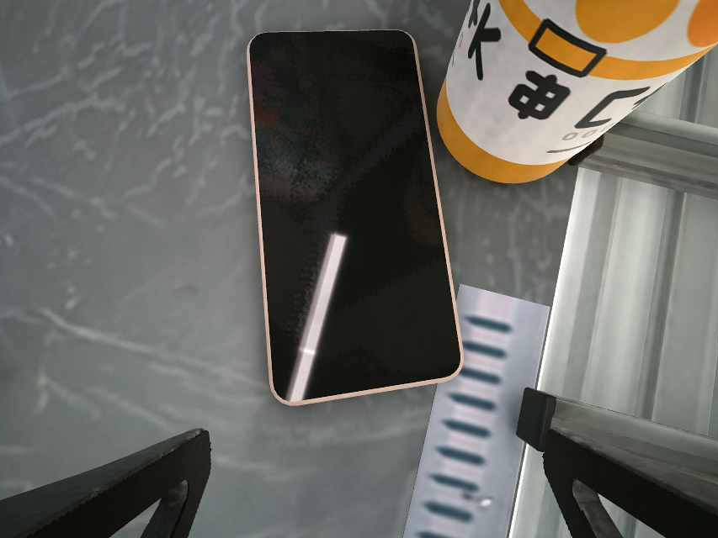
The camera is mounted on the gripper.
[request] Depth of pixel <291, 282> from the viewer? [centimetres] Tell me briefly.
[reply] The camera is 15.7cm from pixel <291, 282>.
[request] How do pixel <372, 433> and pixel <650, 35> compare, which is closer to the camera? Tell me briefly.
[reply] Pixel <650, 35> is nearer the lens.
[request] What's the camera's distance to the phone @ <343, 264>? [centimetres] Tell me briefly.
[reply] The phone @ <343, 264> sits about 15.8cm away.
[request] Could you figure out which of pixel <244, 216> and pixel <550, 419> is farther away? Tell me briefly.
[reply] Pixel <244, 216> lies farther out.
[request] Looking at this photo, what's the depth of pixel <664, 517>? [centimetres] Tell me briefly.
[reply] Its depth is about 6.6cm.
